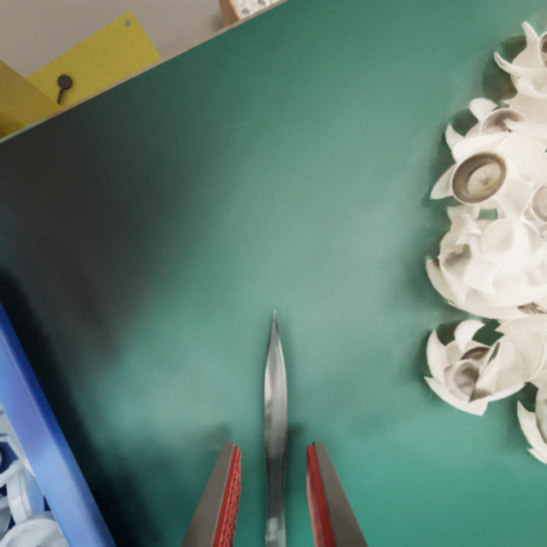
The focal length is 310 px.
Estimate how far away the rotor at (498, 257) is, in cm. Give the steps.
Actual size ≈ 3.5 cm
Edge pixels: (470, 285), (532, 226)
Size in the image = √((532 − 470)² + (285 − 226)²) = 86 px
Distance from the camera = focal length × actual size / size in the image = 310 × 3.5 / 86 = 12.6 cm
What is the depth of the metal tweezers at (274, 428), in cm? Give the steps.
Actual size ≈ 1.2 cm
Edge pixels: (264, 428), (286, 428)
Size in the image = 286 − 264 = 22 px
Distance from the camera = focal length × actual size / size in the image = 310 × 1.2 / 22 = 16.9 cm
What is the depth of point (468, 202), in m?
0.146
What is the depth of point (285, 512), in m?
0.172
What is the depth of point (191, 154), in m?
0.169
